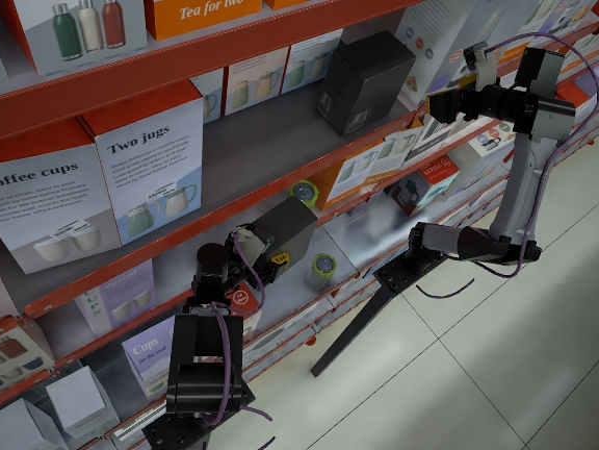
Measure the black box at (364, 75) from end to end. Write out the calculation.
True span ≈ 22.3 cm
Opposite edges: (336, 132), (387, 30)
Span in pixels = √((387 - 336)² + (132 - 30)²) = 114 px
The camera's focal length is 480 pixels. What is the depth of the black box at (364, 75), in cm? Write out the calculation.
Depth = focal length · true span / span in pixels = 480 · 22.3 / 114 = 93.9 cm
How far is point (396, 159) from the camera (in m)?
1.299
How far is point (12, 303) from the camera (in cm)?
69.6
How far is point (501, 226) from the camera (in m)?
0.808
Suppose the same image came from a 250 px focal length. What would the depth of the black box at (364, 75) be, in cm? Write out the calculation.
Depth = focal length · true span / span in pixels = 250 · 22.3 / 114 = 48.9 cm
